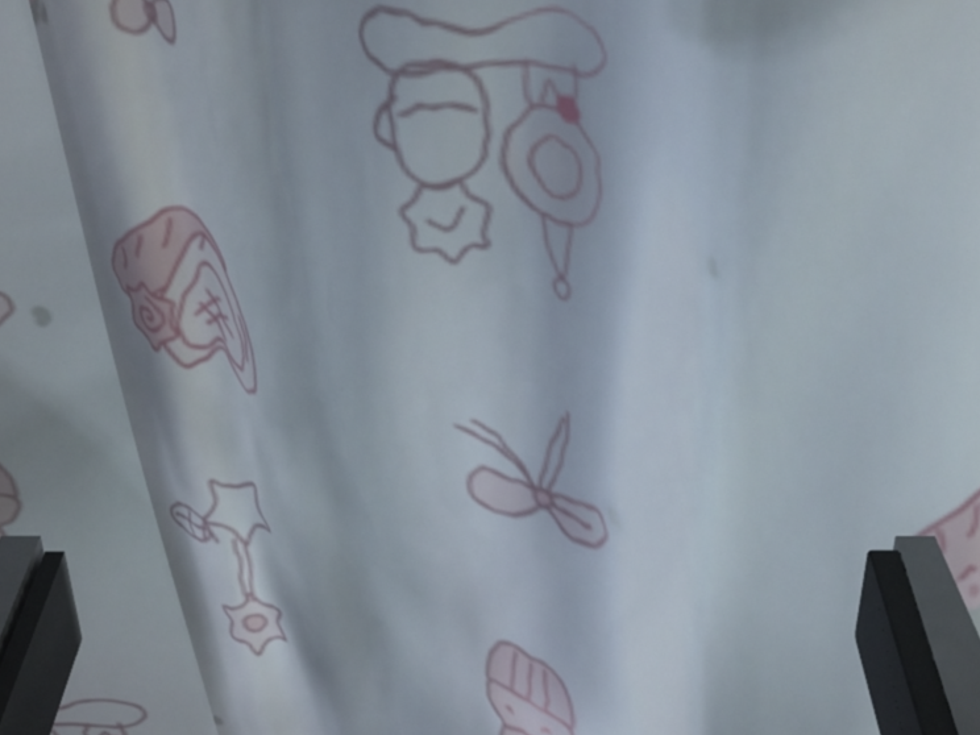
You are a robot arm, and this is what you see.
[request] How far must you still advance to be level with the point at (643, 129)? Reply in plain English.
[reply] 7.5 centimetres from the fingertips.
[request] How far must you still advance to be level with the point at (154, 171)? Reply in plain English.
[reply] 13.6 centimetres from the fingertips.
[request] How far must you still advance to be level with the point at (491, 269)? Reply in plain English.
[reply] 9.2 centimetres from the fingertips.
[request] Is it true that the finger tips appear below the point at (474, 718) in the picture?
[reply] No.
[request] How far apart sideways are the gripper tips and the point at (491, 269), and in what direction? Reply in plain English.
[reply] That's 0.1 centimetres to the right.
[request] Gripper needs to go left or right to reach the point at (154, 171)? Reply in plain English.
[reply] Left, I think.
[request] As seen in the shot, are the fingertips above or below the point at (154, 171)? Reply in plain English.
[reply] The fingertips appear below the point at (154, 171) in the shot.
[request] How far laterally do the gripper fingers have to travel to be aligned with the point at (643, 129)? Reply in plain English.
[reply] For the point at (643, 129): 2.3 centimetres to the right.
